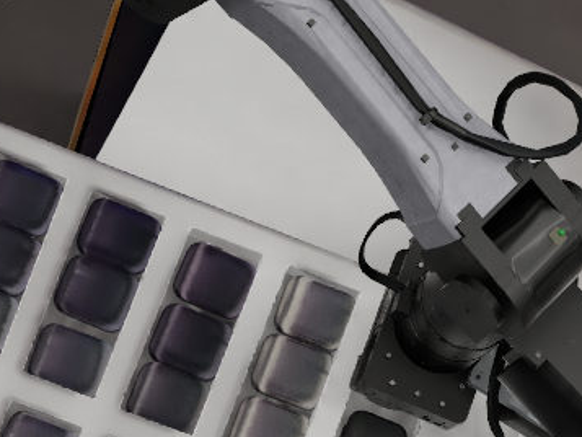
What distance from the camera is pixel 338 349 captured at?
6.395 feet

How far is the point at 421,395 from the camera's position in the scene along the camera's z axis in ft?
6.077

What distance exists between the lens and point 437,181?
1680mm

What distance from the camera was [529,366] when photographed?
1764 millimetres

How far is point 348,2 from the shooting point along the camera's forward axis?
1.672 metres

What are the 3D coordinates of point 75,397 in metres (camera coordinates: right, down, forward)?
(-0.127, 0.105, 1.905)

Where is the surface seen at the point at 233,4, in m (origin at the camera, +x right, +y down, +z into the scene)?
(-0.030, -0.111, 1.679)

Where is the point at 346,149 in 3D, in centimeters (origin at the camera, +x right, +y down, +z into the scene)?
(4.1, -5.2, 240.9)

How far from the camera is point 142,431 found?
1906 mm

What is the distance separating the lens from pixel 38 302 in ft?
6.293

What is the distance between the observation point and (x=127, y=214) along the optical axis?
1952 mm

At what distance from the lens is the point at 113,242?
194.5cm
